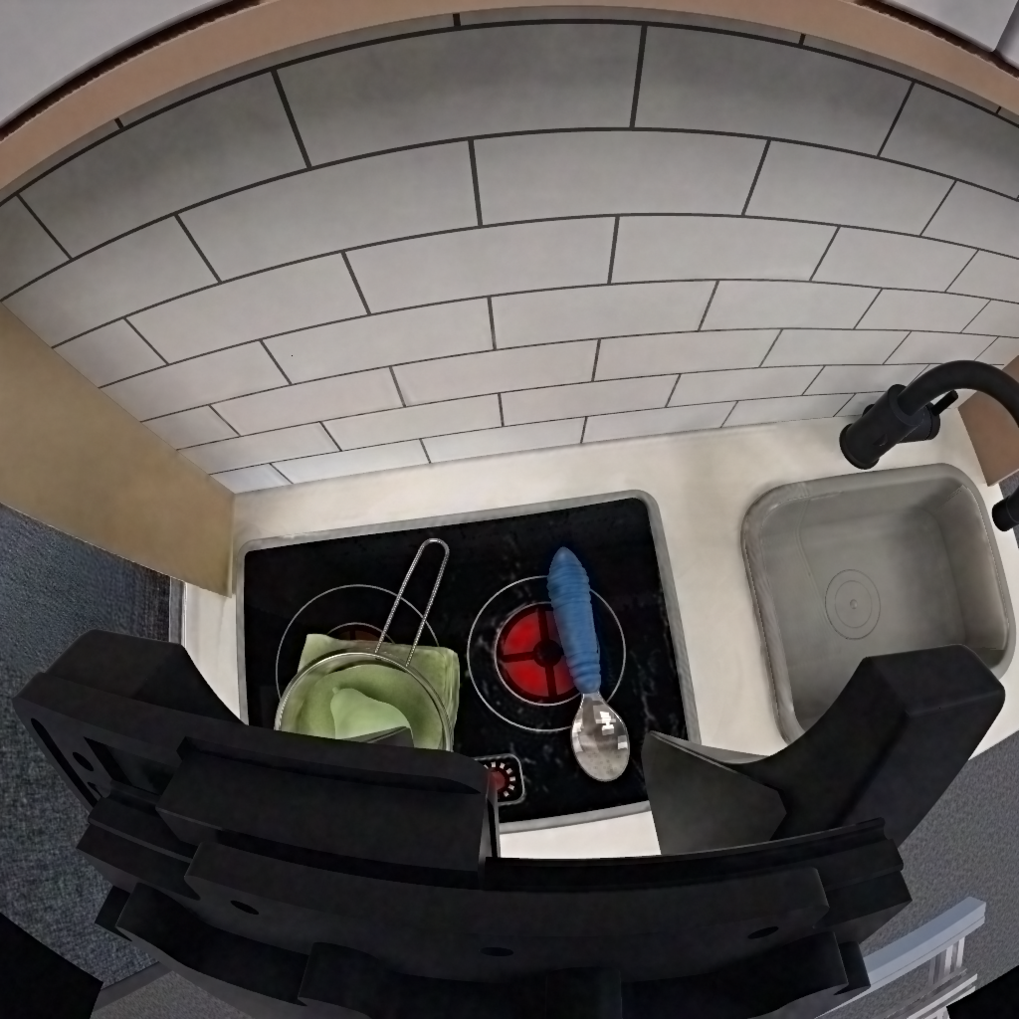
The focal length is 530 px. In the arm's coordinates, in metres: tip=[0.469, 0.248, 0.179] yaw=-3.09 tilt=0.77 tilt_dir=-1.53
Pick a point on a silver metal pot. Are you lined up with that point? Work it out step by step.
Silver metal pot: at (285, 707)
Where the gripper would land if lowered vertically: (529, 718)
Error right in the picture ~ -0.129 m
Error up in the picture ~ -0.002 m
Picture right, in the arm's axes = (cos(yaw), sin(yaw)) = (cos(-3.09), sin(-3.09)) = (-0.999, -0.052)
Picture up, in the arm's axes = (-sin(yaw), cos(yaw)) = (0.052, -0.999)
Move = error right * picture right + error up * picture up = -0.129 * (-0.999, -0.052) + (-0.002) * (0.052, -0.999) = (0.129, 0.009) m
Goal = tip + move = (0.469, 0.248) + (0.129, 0.009) = (0.598, 0.257) m
Length of the move = sqrt(0.129**2 + 0.009**2) = 0.129 m
Lined up (within 0.02 m)? 0.129 >= 0.02, so no
